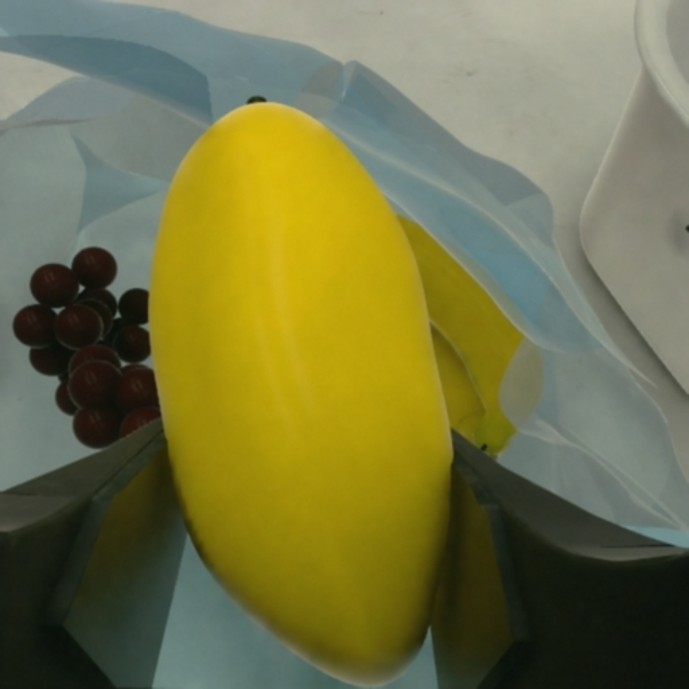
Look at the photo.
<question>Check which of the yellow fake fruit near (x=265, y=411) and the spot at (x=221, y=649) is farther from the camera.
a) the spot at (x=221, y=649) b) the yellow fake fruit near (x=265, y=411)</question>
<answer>a)</answer>
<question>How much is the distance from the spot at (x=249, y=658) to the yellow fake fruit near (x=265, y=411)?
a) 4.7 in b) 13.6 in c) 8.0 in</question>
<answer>c)</answer>
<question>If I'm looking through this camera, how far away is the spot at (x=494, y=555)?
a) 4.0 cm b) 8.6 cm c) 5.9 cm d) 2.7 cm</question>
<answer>b)</answer>
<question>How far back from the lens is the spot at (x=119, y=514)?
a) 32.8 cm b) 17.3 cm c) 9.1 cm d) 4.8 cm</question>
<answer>c)</answer>
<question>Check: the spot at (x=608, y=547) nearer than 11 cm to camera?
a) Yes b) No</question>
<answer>a)</answer>
